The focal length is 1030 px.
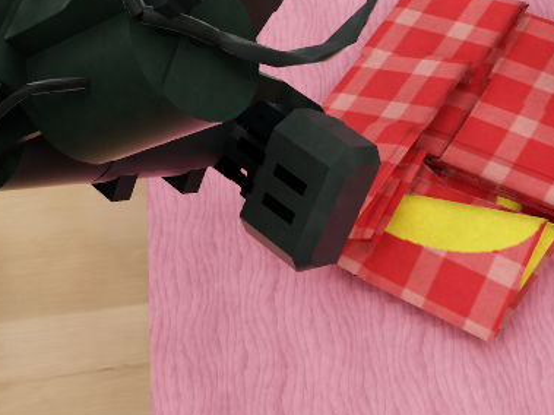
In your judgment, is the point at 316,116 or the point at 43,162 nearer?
the point at 43,162

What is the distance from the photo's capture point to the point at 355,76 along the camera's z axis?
2.182ft

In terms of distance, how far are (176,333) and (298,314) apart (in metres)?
0.071

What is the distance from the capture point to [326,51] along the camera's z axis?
0.346 meters

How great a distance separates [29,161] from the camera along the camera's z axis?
38.0 cm

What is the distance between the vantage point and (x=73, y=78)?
33.3cm

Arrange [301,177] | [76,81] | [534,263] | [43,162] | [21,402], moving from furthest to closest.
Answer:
[21,402]
[534,263]
[301,177]
[43,162]
[76,81]

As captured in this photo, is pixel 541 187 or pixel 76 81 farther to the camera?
pixel 541 187

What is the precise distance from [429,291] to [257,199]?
16.9cm

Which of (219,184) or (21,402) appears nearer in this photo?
(219,184)

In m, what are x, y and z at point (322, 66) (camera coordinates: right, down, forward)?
(0.031, -0.095, 0.692)

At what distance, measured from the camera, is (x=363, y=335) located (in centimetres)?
57.9

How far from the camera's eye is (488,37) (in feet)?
2.139

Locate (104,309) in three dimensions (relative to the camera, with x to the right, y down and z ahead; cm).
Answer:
(-12.0, 7.1, 72.8)

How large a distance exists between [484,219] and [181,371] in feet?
0.621

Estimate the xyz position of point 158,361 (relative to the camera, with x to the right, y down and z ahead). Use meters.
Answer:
(-0.067, 0.087, 0.588)

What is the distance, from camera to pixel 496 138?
0.616 m

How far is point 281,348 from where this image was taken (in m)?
0.581

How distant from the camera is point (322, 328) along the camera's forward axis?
23.02 inches

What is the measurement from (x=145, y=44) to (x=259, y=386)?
292mm

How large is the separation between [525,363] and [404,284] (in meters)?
0.079

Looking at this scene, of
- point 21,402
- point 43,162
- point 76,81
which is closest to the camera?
point 76,81

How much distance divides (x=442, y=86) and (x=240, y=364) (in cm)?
20.7
